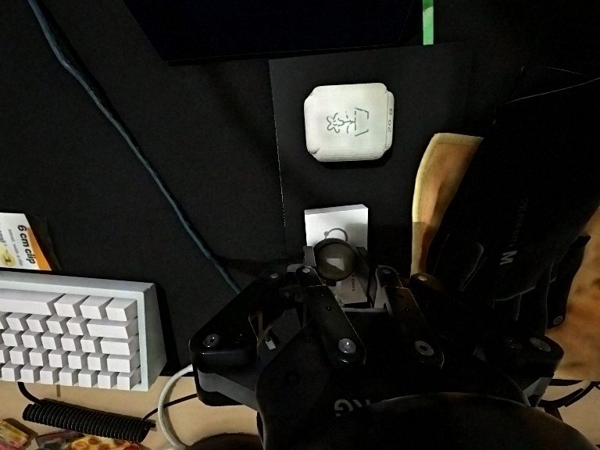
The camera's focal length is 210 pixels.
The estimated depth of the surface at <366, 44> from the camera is fifteen centimetres.
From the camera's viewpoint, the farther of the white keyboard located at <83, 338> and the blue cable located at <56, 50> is the white keyboard.
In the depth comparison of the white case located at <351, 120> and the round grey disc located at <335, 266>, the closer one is the white case.
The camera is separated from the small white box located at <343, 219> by sixteen centimetres.
